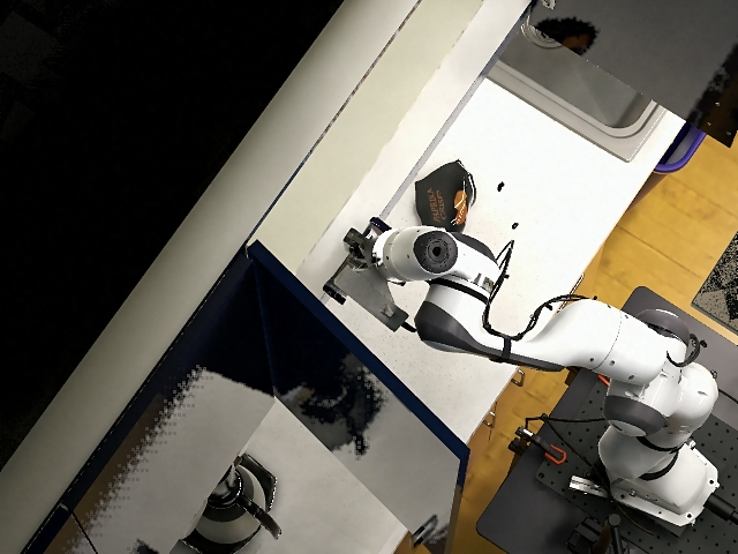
### What distance separates the crumpled orange black bag at (445, 203) from the camera?
16 ft

### Work out how far the coffee carafe at (234, 528) is from the camera's viewpoint.
15 ft

### What is the true 3D distance from the open cupboard door at (421, 465) to the crumpled orange black bag at (445, 203)?
4 ft

